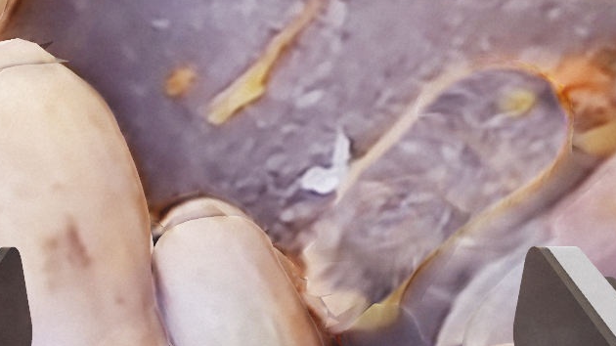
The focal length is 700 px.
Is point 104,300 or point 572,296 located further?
point 104,300

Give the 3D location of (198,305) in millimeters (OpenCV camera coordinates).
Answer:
(-86, 104, 544)

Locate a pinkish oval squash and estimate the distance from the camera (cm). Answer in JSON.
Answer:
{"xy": [75, 182], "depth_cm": 51.3}

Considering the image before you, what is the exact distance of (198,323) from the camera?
547 mm

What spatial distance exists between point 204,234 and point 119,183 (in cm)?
7.9

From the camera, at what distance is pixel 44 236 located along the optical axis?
0.50m

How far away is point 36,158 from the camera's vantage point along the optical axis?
50.1 cm

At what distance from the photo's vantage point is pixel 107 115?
1.851 ft

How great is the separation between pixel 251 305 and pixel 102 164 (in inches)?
6.29

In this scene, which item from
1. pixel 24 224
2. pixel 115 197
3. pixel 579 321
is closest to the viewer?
pixel 579 321

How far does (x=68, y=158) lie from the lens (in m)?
0.51

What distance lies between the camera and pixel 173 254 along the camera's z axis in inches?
21.75

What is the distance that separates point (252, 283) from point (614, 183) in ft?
0.93

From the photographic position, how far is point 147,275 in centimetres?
56.9

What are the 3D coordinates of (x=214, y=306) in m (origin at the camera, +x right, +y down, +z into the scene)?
(-0.073, 0.104, 0.541)

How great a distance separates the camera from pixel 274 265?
580 millimetres

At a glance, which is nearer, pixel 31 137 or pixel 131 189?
pixel 31 137

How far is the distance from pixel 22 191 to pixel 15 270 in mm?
417
